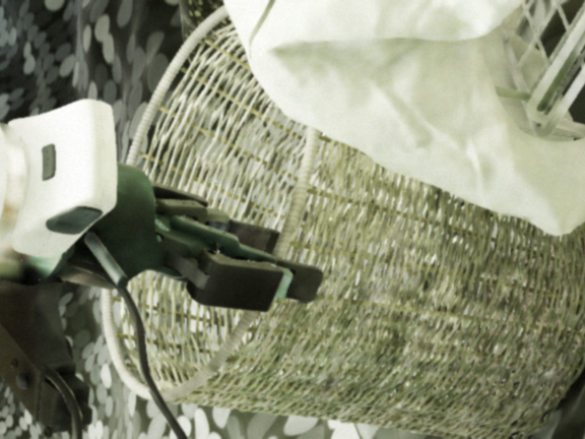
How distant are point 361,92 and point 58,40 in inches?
53.03

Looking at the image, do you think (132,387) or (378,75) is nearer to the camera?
(378,75)

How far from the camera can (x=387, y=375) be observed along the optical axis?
5.149 feet

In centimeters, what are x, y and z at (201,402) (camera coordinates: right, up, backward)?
(-6.0, -12.0, -158.3)

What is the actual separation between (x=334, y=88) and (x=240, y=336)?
0.199 metres

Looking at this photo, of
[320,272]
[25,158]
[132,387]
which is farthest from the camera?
[132,387]

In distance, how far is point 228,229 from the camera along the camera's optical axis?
1487 millimetres

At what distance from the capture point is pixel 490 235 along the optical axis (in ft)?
5.162

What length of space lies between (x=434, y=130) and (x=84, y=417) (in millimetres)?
260

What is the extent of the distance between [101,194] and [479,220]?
348mm

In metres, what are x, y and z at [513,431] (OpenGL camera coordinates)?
(0.152, -0.146, -1.662)

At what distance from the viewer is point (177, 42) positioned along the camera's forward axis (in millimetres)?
2337

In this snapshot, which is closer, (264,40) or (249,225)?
(264,40)

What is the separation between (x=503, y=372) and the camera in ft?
5.286

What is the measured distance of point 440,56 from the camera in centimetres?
138.9

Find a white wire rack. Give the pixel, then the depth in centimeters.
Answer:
(549,126), 144.4 centimeters

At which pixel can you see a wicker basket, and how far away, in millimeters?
(536, 316), 1604 millimeters

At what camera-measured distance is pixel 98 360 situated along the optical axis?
2336 mm

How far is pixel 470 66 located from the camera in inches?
55.15
